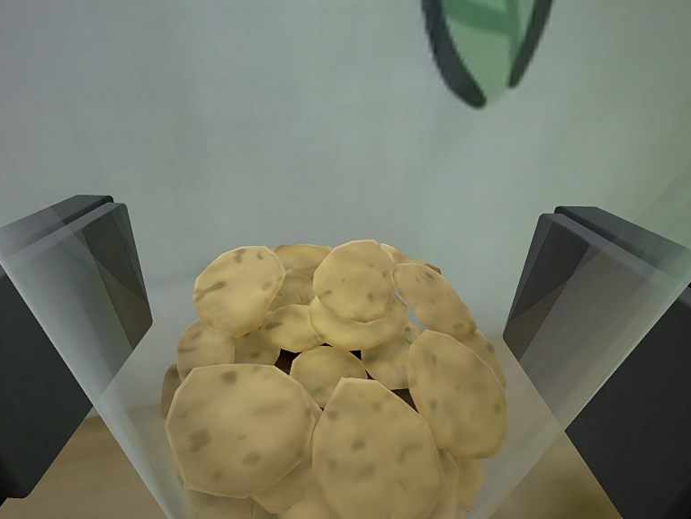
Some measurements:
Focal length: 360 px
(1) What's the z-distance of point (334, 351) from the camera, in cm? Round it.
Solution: 8
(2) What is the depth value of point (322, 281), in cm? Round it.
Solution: 8
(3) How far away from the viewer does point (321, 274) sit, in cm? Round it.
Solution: 8
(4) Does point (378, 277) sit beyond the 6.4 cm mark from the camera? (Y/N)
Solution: Y
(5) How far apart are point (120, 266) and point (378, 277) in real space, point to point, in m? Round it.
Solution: 0.05
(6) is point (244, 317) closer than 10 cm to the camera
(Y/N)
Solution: Y
